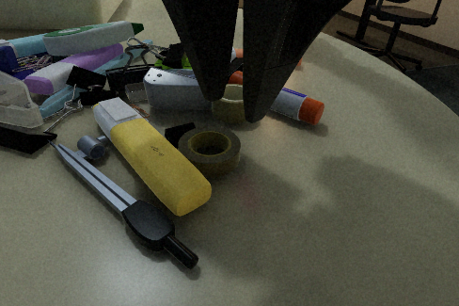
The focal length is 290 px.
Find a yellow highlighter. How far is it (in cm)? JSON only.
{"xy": [160, 172], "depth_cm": 14.4}
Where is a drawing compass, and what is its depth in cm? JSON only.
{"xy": [150, 233], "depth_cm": 12.3}
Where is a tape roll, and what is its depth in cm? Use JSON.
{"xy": [217, 162], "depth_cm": 15.9}
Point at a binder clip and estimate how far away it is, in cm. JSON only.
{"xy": [87, 79], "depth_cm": 23.2}
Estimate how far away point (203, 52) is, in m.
0.139
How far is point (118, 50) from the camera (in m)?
0.303
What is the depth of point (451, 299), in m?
0.116
